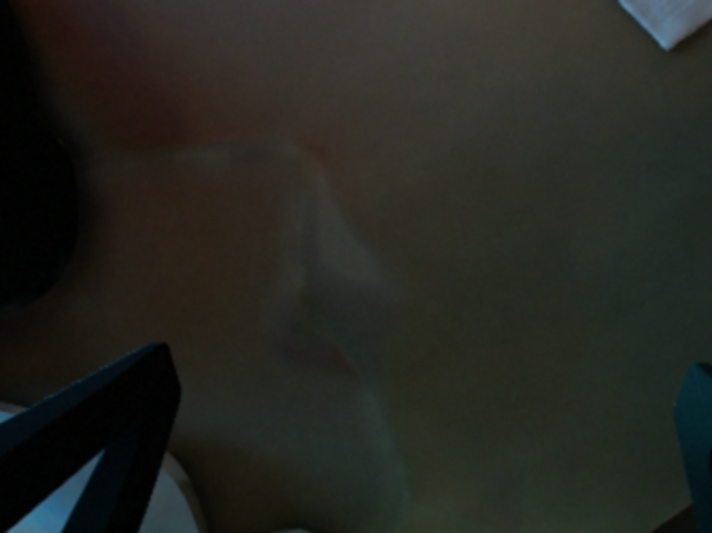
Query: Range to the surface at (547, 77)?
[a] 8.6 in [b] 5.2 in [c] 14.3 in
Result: c
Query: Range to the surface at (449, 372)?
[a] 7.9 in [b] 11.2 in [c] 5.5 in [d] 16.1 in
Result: d
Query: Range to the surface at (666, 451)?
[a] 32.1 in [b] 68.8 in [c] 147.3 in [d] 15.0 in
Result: d
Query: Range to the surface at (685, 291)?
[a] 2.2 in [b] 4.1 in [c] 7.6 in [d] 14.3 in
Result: d
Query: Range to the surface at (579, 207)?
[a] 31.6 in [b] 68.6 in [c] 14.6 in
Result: c
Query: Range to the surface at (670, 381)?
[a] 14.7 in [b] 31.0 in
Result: a
